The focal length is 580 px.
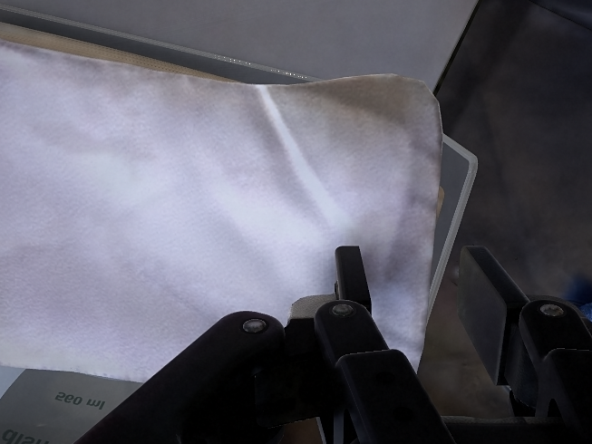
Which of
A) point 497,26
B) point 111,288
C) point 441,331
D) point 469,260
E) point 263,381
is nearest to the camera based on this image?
point 263,381

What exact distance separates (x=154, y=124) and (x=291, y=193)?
4.3 cm

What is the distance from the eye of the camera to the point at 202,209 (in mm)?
169

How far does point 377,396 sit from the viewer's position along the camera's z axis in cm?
8.8

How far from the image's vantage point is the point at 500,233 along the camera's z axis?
1.782 feet

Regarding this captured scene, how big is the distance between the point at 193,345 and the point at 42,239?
8.5 centimetres

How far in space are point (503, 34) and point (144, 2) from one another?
0.30 metres

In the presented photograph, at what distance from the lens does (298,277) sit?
0.17 m

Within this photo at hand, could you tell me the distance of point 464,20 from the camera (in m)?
0.32

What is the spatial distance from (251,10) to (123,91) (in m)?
0.18

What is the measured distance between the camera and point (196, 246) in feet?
0.56

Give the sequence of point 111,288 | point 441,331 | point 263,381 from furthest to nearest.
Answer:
point 441,331 > point 111,288 > point 263,381

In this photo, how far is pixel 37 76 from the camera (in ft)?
0.52

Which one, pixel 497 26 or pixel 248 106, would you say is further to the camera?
pixel 497 26

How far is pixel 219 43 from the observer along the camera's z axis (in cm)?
32.5

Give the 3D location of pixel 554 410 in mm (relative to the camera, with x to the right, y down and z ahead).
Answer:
(44, 32, 98)

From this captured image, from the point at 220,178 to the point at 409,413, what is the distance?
10.0 cm

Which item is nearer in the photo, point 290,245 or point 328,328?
point 328,328

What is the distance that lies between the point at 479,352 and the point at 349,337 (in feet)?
0.18

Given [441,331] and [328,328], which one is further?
[441,331]

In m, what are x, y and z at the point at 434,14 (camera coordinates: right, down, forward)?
(0.078, -0.116, 0.321)

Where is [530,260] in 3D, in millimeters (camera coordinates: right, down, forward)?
(226, 37, 555)

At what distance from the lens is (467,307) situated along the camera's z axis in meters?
0.16
